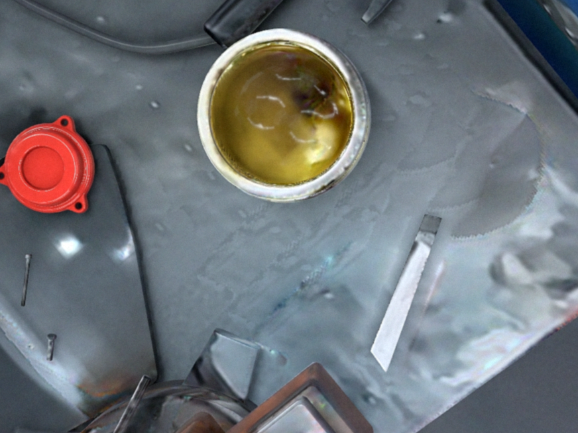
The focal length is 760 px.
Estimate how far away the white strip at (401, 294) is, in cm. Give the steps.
Physical span ≈ 10.9 cm
Edge pixels: (378, 361), (430, 215)
Apparent span = √((430 − 378)² + (361 − 215)²) = 155 px
Depth = focal length × physical span ÷ apparent span = 760 × 10.9 ÷ 155 = 53.4 cm
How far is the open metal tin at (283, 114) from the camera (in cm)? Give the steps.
Physical span ≈ 10.5 cm
Edge pixels: (222, 53), (346, 177)
Apparent span = √((346 − 222)² + (177 − 53)²) = 175 px
Depth = focal length × physical span ÷ apparent span = 760 × 10.5 ÷ 175 = 45.6 cm
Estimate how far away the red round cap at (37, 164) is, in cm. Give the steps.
Physical span ≈ 5.9 cm
Edge pixels: (4, 164), (94, 164)
Apparent span = 94 − 4 = 90 px
Depth = focal length × physical span ÷ apparent span = 760 × 5.9 ÷ 90 = 49.8 cm
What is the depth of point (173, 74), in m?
0.54
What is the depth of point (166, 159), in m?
0.54
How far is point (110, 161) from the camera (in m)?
0.53
